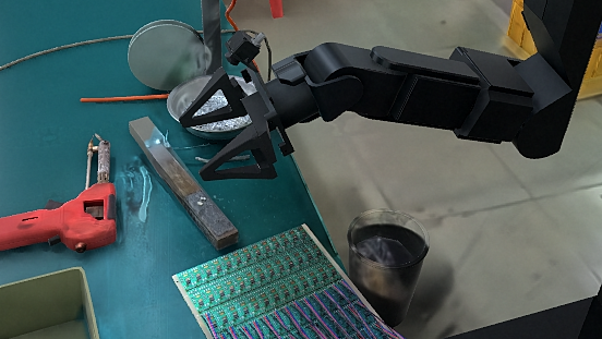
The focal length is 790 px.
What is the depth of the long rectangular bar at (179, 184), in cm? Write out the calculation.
True size ≈ 3.1 cm
Opposite edges: (172, 190), (192, 174)
Size in the image = √((192 − 172)² + (190 − 174)²) = 26 px
Distance from the camera = focal length × true size / size in the image = 790 × 3.1 / 26 = 94.2 cm
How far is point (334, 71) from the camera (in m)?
0.865
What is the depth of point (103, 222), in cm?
87.5
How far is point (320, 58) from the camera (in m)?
0.892
